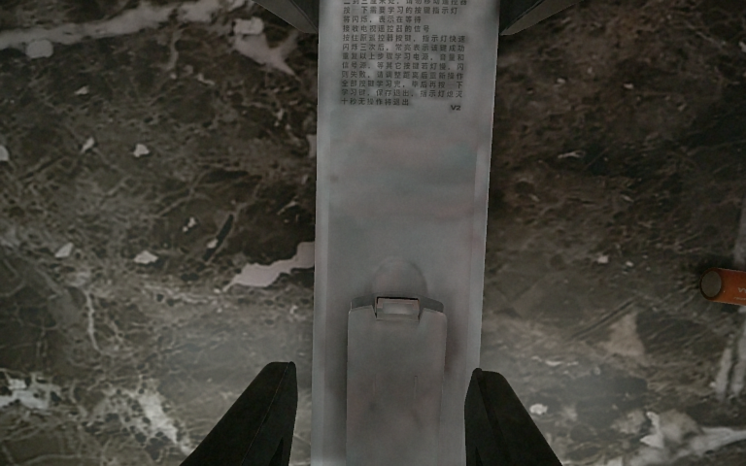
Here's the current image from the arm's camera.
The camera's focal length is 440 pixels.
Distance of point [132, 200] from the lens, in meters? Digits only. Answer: 0.137
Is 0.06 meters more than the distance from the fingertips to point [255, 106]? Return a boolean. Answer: False
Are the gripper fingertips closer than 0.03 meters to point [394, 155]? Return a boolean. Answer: False
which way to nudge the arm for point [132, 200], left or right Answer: left
